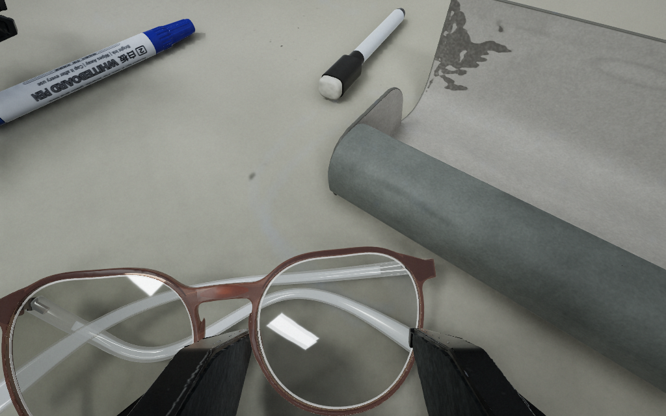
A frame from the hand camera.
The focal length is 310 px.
With the gripper as reference, the white marker seen at (66, 84) sits to the left.
Relative to the camera, the white marker seen at (66, 84) sits at a depth of 17 cm.
